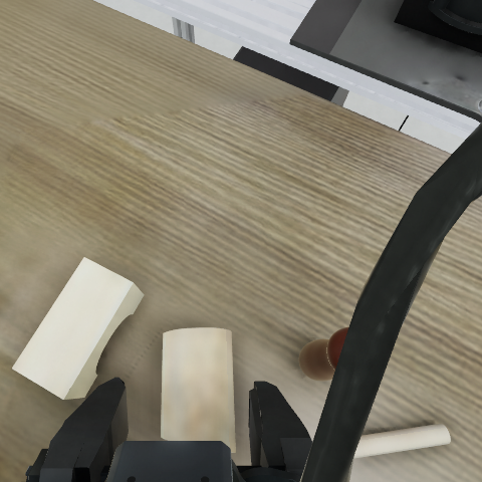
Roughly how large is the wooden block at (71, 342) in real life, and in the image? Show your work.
Real size ≈ 6.0 cm
Endpoints: (44, 388), (114, 273)
Size in pixels = √((114 − 44)² + (388 − 273)²) = 135 px
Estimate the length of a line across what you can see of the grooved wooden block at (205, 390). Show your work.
Real size ≈ 3.3 cm
Endpoints: (161, 390), (233, 390)
Size in pixels = 233 − 161 = 72 px
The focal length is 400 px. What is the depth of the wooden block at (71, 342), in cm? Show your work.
Distance = focal length × real size ÷ size in pixels = 400 × 6.0 ÷ 135 = 17.8 cm
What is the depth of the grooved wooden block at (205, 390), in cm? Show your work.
Distance = focal length × real size ÷ size in pixels = 400 × 3.3 ÷ 72 = 18.3 cm
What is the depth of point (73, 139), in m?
0.255
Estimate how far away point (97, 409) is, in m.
0.142
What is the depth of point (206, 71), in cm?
27.1
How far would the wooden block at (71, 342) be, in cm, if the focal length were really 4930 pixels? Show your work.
Distance = focal length × real size ÷ size in pixels = 4930 × 6.0 ÷ 135 = 219.1 cm
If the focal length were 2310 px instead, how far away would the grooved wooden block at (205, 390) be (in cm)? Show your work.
Distance = focal length × real size ÷ size in pixels = 2310 × 3.3 ÷ 72 = 105.9 cm
